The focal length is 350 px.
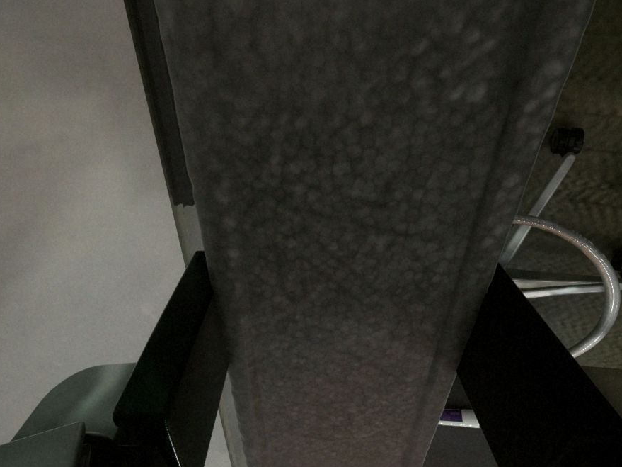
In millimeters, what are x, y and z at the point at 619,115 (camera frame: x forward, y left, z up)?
(815, -714, 271)

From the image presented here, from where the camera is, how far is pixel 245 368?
0.071 metres

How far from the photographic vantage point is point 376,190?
0.165 ft

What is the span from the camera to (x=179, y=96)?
0.043 m

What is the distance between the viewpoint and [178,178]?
180 millimetres

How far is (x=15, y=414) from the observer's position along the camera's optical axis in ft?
0.421

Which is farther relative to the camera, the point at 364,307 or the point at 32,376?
the point at 32,376

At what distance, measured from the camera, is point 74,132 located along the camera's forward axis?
129mm

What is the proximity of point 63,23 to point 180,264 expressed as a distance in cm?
12.6

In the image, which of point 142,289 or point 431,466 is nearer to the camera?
point 142,289

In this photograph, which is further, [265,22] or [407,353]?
[407,353]

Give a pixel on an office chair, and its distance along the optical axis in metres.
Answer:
[570,137], 0.822 metres

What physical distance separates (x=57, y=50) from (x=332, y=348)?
5.26 inches

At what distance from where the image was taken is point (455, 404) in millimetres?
412

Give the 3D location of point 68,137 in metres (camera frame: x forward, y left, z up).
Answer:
(0.127, 0.089, 0.035)

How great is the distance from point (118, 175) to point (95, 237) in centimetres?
2.9

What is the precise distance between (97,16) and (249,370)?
140 mm

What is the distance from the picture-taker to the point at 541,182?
0.945 meters
